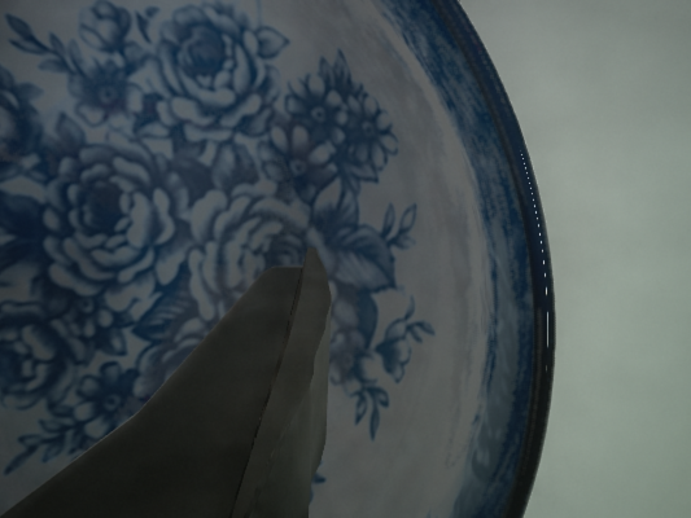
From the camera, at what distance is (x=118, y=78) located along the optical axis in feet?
0.45

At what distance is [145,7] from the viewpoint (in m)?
0.13

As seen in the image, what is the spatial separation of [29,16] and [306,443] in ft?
0.33

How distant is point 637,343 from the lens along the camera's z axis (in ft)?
0.44

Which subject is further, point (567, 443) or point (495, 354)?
point (567, 443)

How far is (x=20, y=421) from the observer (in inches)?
5.71

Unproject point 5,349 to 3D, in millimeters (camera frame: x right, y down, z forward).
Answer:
(-56, 15, 146)

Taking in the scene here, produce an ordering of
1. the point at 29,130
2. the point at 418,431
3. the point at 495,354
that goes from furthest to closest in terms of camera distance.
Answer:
the point at 29,130 > the point at 418,431 > the point at 495,354

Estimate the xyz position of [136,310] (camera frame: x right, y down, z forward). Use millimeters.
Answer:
(-34, 8, 146)

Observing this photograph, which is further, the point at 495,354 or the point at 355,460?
the point at 355,460

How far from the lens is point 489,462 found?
0.09m

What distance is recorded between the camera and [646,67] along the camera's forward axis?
12.9cm

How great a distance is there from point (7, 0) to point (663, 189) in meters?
0.10

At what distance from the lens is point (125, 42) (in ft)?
0.43

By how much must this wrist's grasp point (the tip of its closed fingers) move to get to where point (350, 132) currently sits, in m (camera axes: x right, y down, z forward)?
(-0.016, -0.023, 0.040)

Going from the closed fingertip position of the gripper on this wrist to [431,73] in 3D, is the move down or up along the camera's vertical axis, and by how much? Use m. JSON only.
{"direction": "up", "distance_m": 0.024}

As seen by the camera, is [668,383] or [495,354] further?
[668,383]

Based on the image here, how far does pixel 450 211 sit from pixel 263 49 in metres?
0.04

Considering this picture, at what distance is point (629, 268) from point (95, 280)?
85 millimetres

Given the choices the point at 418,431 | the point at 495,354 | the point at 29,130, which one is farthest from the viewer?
the point at 29,130

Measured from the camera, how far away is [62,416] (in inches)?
5.75

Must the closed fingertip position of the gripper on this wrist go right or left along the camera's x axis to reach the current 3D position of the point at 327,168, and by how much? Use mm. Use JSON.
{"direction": "left", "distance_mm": 19}

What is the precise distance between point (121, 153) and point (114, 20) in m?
0.02

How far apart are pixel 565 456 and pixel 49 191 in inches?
3.67

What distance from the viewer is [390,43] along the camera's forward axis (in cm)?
10.2

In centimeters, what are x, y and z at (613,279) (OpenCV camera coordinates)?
(4.1, 0.3, 13.5)

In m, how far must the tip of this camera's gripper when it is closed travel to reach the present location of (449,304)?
0.03
